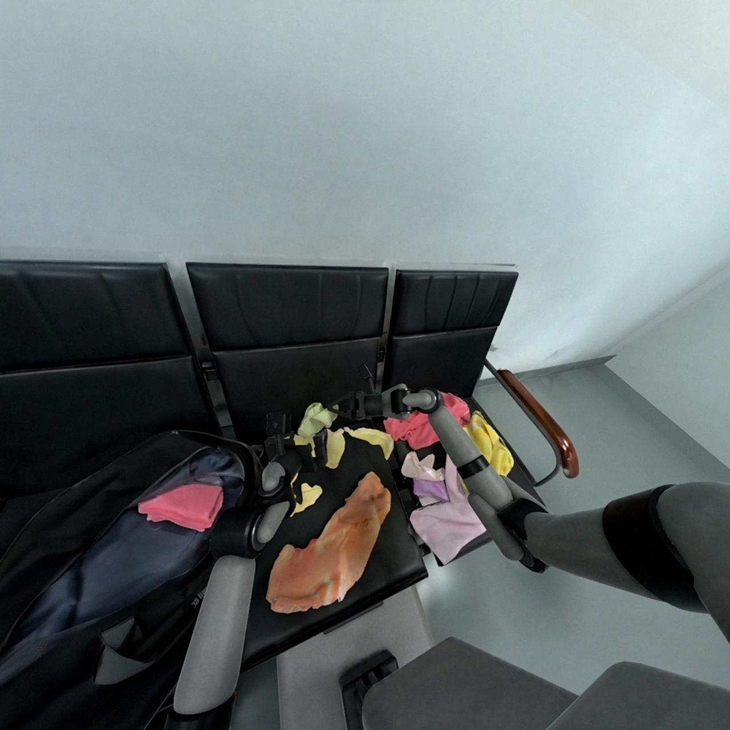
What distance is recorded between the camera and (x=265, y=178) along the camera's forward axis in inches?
18.57

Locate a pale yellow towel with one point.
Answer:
[365,434]

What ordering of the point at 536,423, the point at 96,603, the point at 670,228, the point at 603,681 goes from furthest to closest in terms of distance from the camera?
the point at 670,228
the point at 536,423
the point at 96,603
the point at 603,681

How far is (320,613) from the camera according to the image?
560 millimetres

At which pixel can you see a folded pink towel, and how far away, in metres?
[173,505], 0.586 metres

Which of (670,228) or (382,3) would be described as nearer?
(382,3)

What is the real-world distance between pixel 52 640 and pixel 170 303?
64.1 centimetres

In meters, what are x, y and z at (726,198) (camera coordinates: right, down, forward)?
(1.518, -0.699, 0.973)

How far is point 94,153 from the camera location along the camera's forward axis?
0.381 meters

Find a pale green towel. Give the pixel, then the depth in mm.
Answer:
(311,420), 604 mm

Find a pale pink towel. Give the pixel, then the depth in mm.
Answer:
[410,462], 825 mm

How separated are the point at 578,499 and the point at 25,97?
2.312 meters

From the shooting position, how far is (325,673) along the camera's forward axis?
65.4 centimetres

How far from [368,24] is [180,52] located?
28.9 cm

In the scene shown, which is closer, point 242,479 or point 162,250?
point 162,250

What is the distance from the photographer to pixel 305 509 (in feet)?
2.258

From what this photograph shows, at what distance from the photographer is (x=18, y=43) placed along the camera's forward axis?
11.71 inches

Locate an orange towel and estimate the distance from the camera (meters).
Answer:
(344, 563), 0.611 meters

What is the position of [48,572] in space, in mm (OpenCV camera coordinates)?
(-640, 420, 467)

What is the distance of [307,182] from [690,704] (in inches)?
29.52

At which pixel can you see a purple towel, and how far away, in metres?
(440, 489), 0.763 metres

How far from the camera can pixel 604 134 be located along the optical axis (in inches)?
24.24

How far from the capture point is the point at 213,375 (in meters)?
0.660
